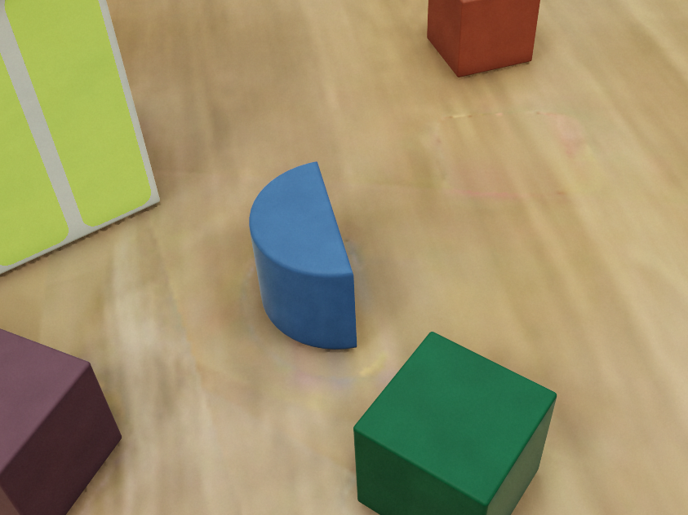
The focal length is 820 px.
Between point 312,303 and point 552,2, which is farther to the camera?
point 552,2

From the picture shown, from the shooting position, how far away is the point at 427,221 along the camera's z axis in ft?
0.689

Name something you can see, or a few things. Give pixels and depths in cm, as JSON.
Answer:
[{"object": "small dark purple cube", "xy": [34, 413], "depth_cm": 14.2}, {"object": "small green cube", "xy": [459, 417], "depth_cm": 13.8}, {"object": "small blue block", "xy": [318, 309], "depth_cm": 17.1}, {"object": "small red cube", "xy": [480, 15], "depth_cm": 24.1}]

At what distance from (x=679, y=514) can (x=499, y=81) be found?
0.144m

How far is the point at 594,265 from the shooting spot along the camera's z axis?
197 millimetres

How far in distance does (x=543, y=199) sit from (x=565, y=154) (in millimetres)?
21

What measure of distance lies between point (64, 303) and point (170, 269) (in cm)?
2.6

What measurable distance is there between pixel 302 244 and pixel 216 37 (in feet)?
0.442

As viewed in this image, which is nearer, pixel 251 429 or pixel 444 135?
pixel 251 429

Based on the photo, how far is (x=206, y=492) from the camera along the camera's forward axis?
0.520 ft

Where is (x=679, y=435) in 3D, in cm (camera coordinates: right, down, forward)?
(6.7, 3.6, 16.3)

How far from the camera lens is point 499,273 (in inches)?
7.72

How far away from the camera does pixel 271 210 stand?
177 millimetres

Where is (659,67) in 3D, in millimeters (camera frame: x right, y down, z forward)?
(98, -59, 255)

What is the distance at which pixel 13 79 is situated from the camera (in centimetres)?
17.5

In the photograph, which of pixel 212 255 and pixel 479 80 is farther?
pixel 479 80

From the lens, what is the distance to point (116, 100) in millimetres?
192

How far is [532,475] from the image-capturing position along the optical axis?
15.4cm
